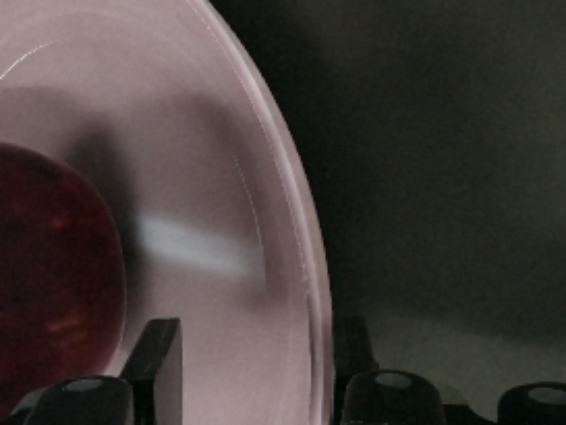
**When you look at this photo, can you tell me which of the two, pixel (48, 59) or pixel (224, 309), is positioned farther away from the camera that took it?
1. pixel (224, 309)
2. pixel (48, 59)**
2

**If I'm looking through this camera, how far away is pixel (432, 9)?
1. 14.7 cm
2. 10.1 cm**
1

**how far is pixel (224, 309) from pixel (158, 9) in real life
1. 7.5 cm
2. 5.1 cm**
1

